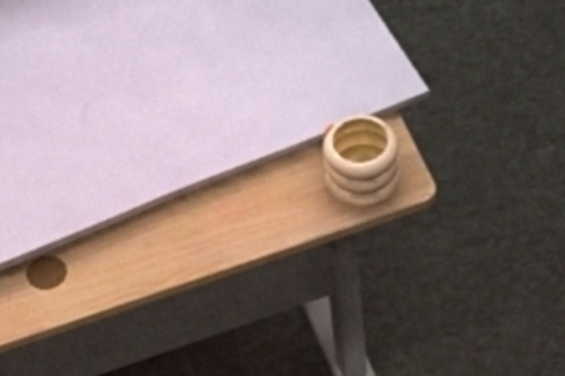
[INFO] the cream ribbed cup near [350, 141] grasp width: 0.10 metres
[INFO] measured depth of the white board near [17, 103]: 4.40 metres
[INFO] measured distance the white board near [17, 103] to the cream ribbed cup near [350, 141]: 0.48 metres
